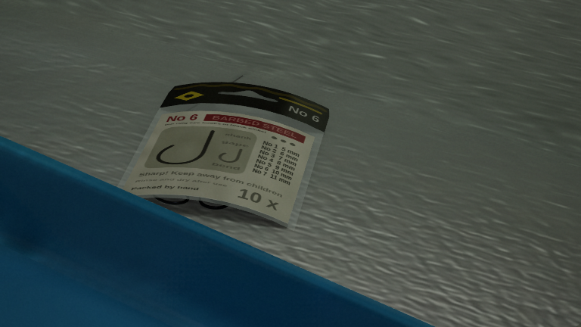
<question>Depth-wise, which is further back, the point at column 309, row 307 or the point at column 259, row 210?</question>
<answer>The point at column 259, row 210</answer>
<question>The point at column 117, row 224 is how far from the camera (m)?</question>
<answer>0.574 m</answer>
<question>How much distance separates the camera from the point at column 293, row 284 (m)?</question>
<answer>0.539 m</answer>
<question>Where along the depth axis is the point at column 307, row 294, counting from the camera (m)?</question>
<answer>0.536 m</answer>
